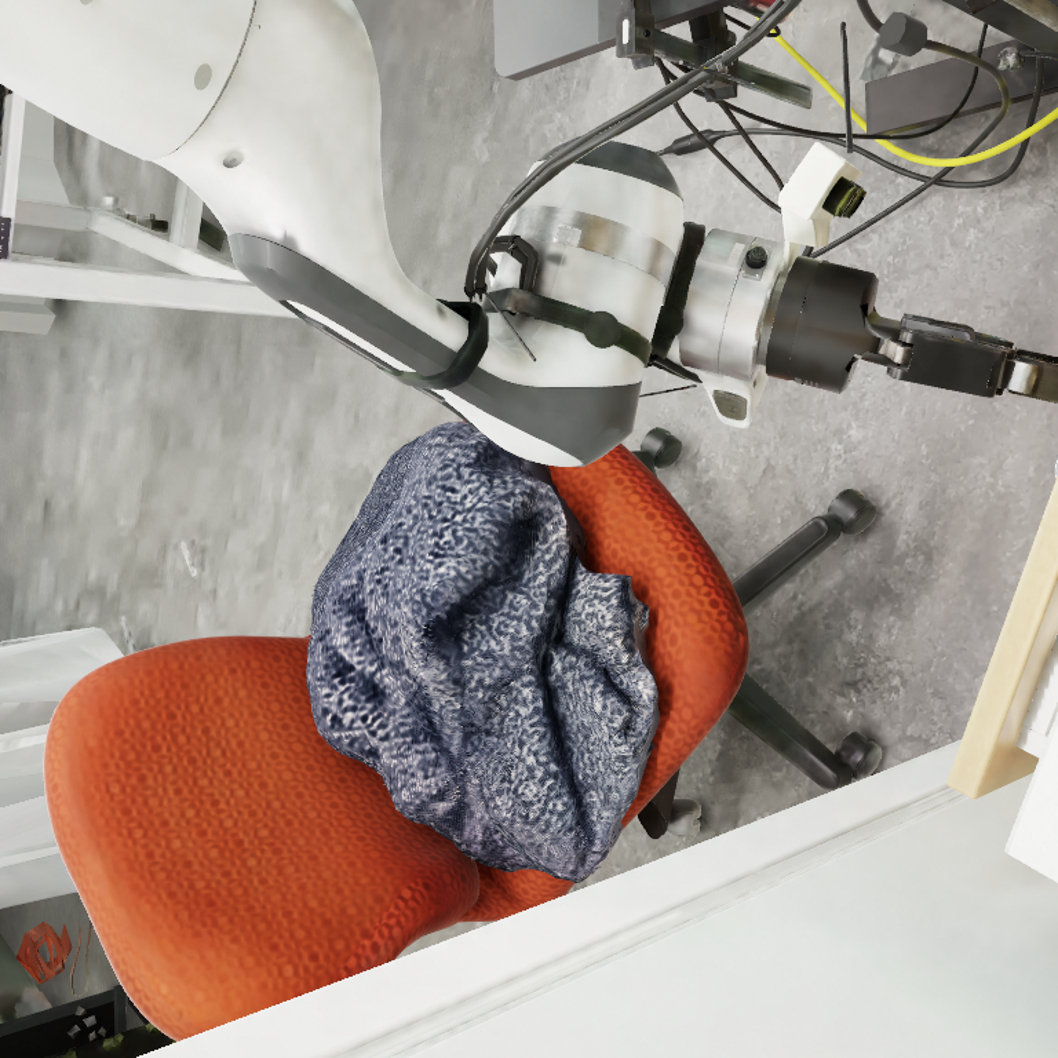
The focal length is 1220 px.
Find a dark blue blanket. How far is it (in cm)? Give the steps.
Pixel: (536, 765)
Edge pixels: (406, 817), (576, 518)
Apparent size = √((576 − 406)² + (817 − 518)²) = 344 px
Actual size ≈ 39.5 cm
Depth = focal length × actual size ÷ apparent size = 1220 × 39.5 ÷ 344 = 140.1 cm
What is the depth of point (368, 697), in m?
1.40
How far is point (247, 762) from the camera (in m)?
1.44
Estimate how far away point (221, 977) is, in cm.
122.7
